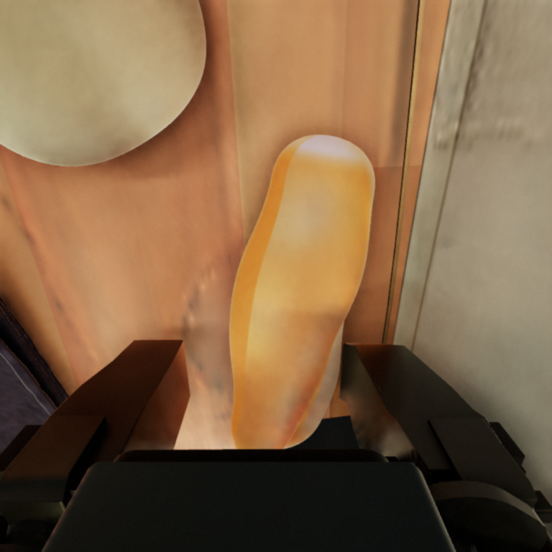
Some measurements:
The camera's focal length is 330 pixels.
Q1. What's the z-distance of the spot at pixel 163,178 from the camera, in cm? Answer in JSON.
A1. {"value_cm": 9.1}

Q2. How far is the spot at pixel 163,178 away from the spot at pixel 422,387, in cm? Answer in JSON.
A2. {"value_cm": 8.4}

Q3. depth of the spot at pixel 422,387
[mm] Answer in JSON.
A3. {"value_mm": 74}

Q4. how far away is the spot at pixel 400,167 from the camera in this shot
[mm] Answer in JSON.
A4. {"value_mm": 100}

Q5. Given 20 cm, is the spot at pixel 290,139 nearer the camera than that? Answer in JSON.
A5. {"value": true}

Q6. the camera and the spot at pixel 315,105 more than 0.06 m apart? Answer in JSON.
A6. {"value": true}

